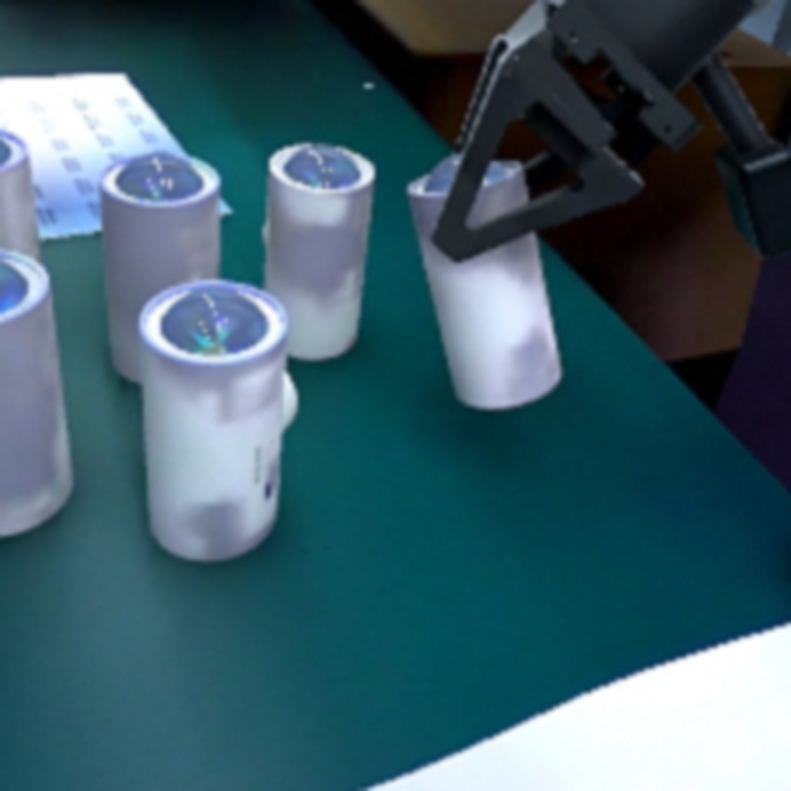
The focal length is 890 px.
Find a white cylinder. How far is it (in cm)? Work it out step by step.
Pixel: (491, 306)
Edges: (431, 293), (542, 267)
Apparent span = √((542 − 431)² + (293 − 267)²) = 114 px
True span ≈ 4.7 cm
Distance = focal length × true span / apparent span = 890 × 4.7 / 114 = 36.7 cm
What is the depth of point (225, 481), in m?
0.31
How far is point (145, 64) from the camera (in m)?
0.72
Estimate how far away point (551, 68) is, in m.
0.30
